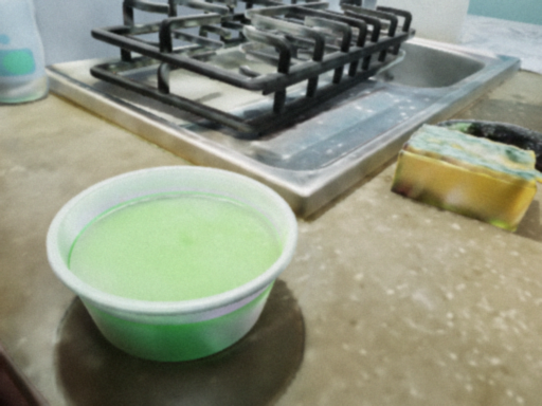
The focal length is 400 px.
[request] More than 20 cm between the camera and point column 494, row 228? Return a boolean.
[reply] true
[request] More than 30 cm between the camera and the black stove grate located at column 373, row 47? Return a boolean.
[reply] true
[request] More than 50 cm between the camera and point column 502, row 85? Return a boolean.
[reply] true
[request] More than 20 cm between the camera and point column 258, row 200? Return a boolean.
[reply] true
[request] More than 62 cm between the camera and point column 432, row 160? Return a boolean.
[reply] false
